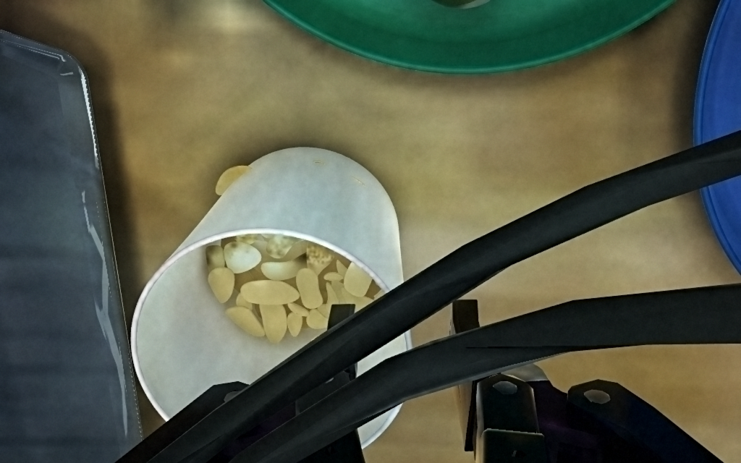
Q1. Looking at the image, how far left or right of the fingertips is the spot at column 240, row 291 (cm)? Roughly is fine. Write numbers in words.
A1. left: five centimetres

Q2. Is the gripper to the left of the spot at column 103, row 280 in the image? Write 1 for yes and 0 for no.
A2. 0

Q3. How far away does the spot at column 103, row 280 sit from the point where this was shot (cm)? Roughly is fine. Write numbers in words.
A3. twenty-six centimetres

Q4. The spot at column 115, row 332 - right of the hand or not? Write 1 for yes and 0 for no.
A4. 0

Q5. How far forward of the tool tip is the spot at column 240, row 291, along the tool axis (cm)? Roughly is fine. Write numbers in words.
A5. four centimetres

